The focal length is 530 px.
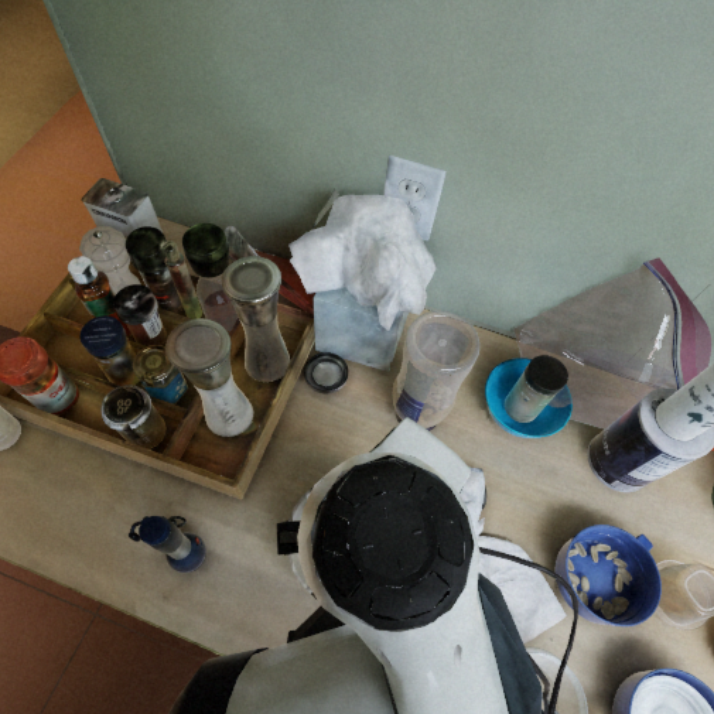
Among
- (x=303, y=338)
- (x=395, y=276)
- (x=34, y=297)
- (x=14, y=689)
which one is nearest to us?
(x=395, y=276)

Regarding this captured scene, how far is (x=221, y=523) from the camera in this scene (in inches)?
25.41

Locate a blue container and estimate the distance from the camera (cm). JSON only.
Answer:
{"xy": [506, 372], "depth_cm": 75.0}

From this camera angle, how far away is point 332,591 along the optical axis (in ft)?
0.702

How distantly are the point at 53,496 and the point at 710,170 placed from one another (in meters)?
0.807

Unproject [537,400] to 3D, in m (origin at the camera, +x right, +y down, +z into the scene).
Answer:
(0.228, 0.055, 0.665)

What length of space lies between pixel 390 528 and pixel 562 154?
0.466m

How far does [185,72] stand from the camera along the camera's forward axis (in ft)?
2.045

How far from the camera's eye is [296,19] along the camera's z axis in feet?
1.708

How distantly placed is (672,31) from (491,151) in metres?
0.184

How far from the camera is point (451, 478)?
377 millimetres

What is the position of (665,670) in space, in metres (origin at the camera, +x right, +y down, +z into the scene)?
(0.320, 0.326, 0.547)

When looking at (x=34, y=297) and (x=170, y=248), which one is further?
(x=34, y=297)

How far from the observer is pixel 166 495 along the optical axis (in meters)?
0.659

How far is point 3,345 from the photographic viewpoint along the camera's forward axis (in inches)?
24.14

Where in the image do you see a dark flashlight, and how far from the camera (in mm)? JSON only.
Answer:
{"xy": [191, 549], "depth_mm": 584}

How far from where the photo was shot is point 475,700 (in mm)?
226

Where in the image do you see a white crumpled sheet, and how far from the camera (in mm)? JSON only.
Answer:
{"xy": [352, 253], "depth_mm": 639}

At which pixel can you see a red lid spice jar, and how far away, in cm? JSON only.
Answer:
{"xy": [55, 388], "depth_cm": 65.0}

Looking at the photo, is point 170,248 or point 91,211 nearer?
point 170,248

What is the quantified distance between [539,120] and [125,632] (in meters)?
1.490

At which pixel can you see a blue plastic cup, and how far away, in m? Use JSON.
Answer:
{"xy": [648, 577], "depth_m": 0.609}
